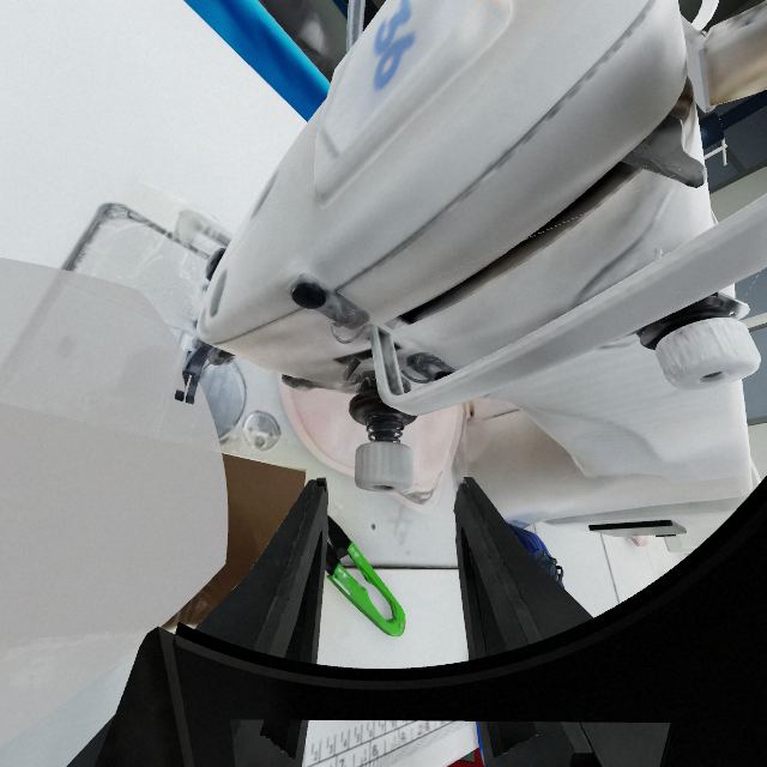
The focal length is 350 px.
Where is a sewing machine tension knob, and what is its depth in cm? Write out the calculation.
Position in the image: (373, 463)
Endpoints: (354, 466), (413, 466)
Span in pixels = 413 - 354 = 59 px
Physical span ≈ 1.8 cm
Distance = focal length * physical span / span in pixels = 350 * 1.8 / 59 = 10.7 cm
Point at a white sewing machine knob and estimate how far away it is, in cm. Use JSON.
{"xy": [714, 350], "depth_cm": 6.5}
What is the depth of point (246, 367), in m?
0.228
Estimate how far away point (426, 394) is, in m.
0.070
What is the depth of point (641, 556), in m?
0.845
